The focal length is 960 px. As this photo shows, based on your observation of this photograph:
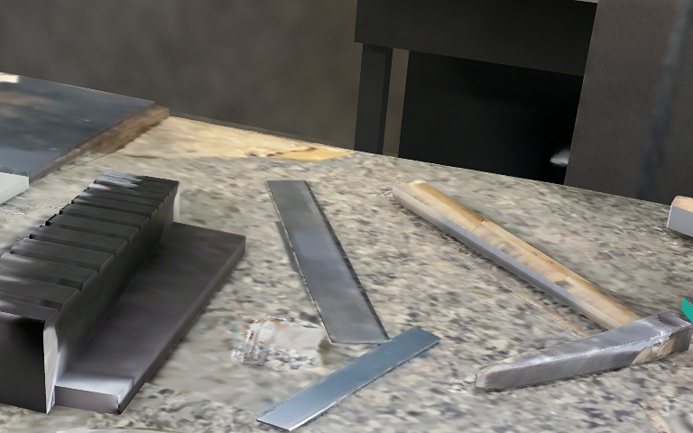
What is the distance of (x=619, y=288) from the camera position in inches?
27.48

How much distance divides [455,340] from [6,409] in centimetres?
27.3

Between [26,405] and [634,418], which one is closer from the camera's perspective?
[26,405]

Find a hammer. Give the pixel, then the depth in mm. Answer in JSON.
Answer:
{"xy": [518, 256], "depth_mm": 692}

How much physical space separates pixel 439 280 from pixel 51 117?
42.4 centimetres

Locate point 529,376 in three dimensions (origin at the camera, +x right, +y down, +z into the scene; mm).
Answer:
(108, 95, 567)

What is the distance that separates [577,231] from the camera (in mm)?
784

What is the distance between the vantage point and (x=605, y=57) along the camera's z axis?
1150 millimetres

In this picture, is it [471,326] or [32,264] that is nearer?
[32,264]

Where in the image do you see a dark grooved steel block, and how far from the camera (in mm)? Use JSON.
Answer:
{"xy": [58, 336], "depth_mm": 510}

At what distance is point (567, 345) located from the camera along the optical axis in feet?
1.914

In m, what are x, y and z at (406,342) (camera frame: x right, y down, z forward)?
(0.038, 0.079, 0.601)

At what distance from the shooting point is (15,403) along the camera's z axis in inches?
20.21

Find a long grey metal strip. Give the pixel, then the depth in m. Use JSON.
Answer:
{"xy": [308, 226], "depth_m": 0.747}

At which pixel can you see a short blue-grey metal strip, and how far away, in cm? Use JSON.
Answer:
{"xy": [355, 369], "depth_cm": 56.9}

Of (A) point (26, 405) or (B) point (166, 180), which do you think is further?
(B) point (166, 180)

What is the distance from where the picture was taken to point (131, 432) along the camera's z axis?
0.496 metres

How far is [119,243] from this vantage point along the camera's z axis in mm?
590

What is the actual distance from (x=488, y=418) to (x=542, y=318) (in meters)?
0.128

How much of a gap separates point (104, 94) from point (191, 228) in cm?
33.0

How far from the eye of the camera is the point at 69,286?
1.754ft
